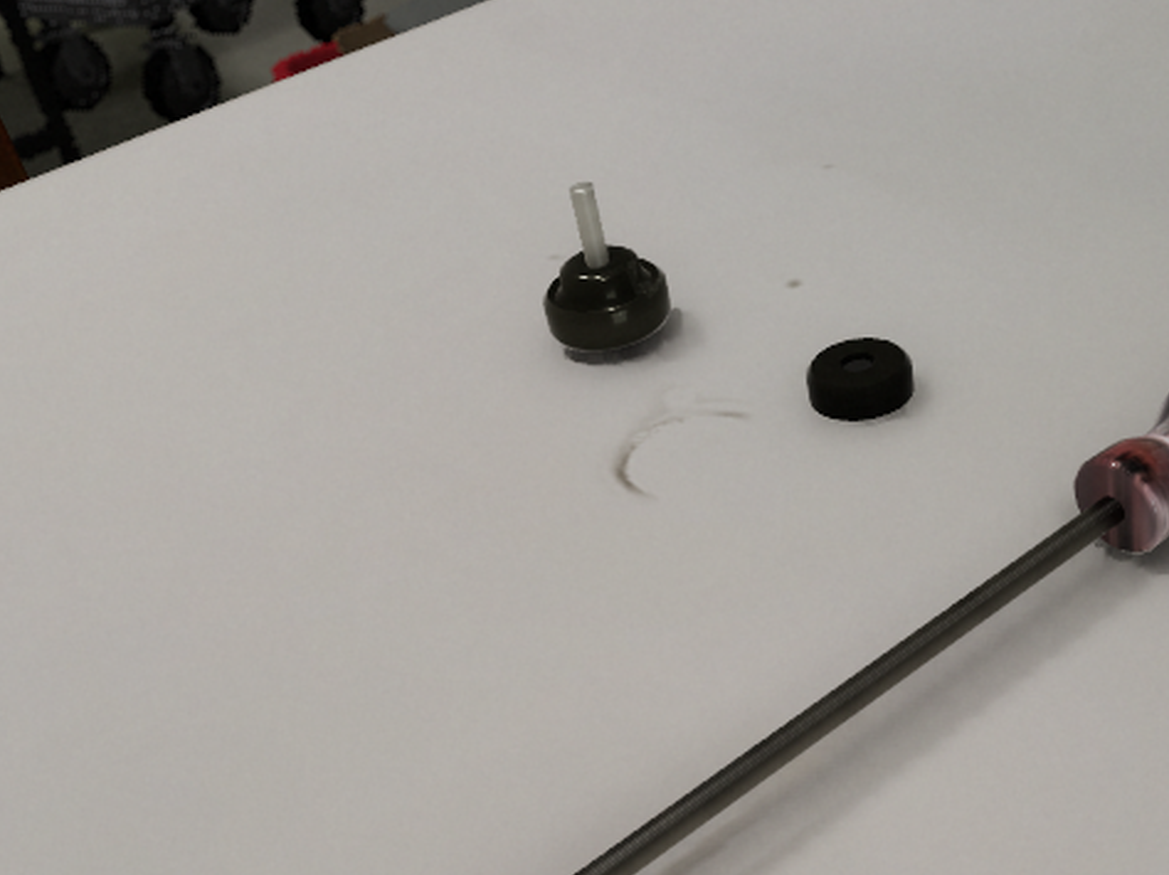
the small black cap nut @ 866,378 distance from lens: 307 millimetres.
width (the small black cap nut @ 866,378): 20 millimetres.
depth at the black knob screw @ 635,304: 340 millimetres.
